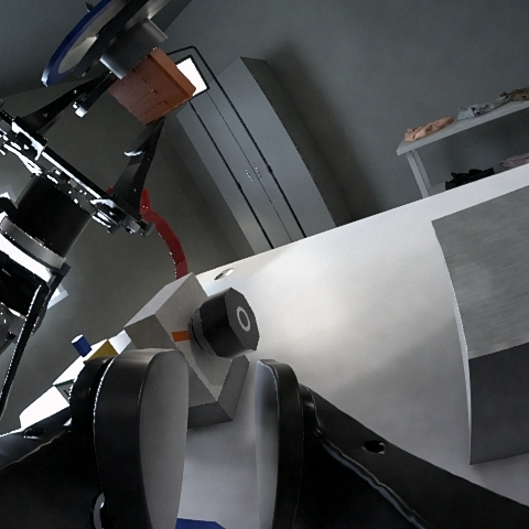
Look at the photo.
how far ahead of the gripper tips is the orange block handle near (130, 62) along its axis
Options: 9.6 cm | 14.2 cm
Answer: 9.6 cm
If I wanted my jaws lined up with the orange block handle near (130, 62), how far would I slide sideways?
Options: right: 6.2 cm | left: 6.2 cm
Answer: left: 6.2 cm
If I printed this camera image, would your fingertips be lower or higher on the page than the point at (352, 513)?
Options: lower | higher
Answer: higher
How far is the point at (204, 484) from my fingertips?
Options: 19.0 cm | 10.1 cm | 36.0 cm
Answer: 19.0 cm
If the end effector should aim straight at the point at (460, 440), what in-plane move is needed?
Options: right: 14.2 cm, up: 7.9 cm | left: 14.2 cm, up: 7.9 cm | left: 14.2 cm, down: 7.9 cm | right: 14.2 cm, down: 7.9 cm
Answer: right: 14.2 cm, down: 7.9 cm
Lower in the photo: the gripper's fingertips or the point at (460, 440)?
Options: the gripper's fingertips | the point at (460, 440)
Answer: the point at (460, 440)
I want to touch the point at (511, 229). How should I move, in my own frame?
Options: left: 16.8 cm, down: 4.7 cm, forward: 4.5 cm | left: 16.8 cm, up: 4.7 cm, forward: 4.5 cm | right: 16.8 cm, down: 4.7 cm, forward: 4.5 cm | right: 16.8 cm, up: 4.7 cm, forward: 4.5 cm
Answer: right: 16.8 cm, up: 4.7 cm, forward: 4.5 cm
